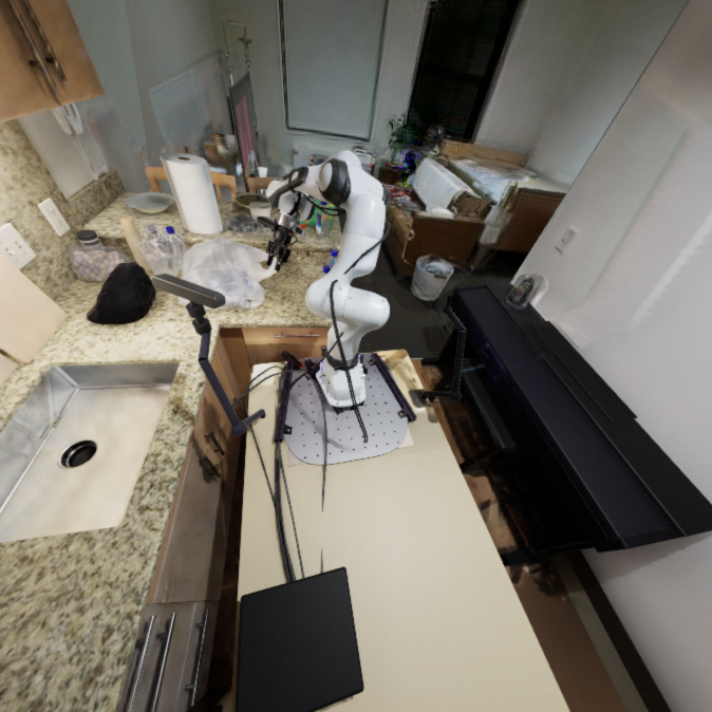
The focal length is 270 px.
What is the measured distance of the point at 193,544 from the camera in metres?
0.87

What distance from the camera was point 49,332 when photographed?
94.9 cm

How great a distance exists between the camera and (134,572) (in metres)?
0.59

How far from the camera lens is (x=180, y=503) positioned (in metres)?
0.79

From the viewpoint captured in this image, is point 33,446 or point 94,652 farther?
point 33,446

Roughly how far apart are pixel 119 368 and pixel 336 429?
786 mm

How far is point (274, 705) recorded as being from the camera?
1.681ft

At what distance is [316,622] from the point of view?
0.59 m

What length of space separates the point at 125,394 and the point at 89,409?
10.4 centimetres

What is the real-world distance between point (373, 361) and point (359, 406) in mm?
222

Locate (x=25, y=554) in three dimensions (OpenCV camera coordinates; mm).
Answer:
(-695, 414, 589)

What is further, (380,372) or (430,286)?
(430,286)

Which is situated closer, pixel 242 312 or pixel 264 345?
pixel 242 312

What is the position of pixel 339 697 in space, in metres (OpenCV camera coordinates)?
(-0.029, 0.657, 0.526)

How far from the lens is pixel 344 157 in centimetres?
76.0

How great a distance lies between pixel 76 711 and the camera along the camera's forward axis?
46.9 cm

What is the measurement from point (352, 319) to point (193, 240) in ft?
3.34

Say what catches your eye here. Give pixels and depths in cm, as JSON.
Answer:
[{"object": "sink cabinet door", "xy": [202, 492], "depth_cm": 95.0}]
